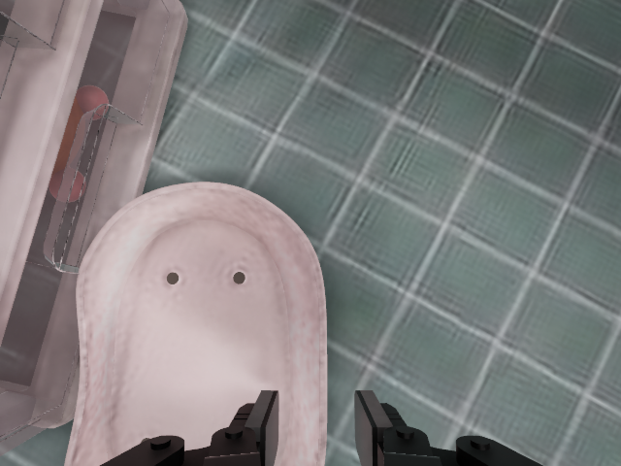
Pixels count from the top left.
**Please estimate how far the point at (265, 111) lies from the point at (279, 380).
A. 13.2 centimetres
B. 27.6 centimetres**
A. 13.2 centimetres

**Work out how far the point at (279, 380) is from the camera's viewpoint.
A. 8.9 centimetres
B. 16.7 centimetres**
B. 16.7 centimetres

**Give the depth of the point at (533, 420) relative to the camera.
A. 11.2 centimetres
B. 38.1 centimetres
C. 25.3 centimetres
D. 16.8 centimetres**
D. 16.8 centimetres

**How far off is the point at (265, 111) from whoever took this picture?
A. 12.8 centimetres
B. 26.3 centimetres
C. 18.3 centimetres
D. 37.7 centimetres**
C. 18.3 centimetres

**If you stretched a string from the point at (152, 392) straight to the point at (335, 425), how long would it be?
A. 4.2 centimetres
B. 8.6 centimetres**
B. 8.6 centimetres

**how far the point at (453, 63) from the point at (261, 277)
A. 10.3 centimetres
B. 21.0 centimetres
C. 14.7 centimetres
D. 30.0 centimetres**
C. 14.7 centimetres

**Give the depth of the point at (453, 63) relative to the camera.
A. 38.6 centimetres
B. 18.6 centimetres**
B. 18.6 centimetres

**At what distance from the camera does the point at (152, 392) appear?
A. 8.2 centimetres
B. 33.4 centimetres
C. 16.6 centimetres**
C. 16.6 centimetres

